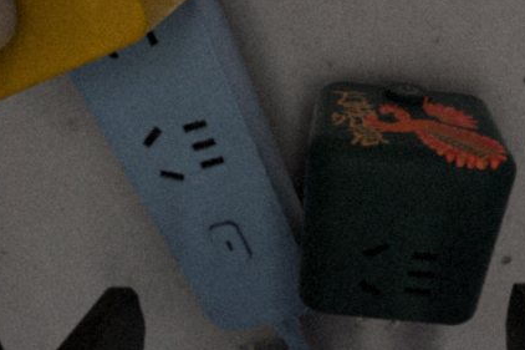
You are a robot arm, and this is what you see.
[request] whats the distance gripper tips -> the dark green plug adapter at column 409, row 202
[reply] 0.047 m
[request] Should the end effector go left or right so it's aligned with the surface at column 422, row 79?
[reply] right
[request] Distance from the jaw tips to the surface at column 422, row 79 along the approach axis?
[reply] 0.099 m
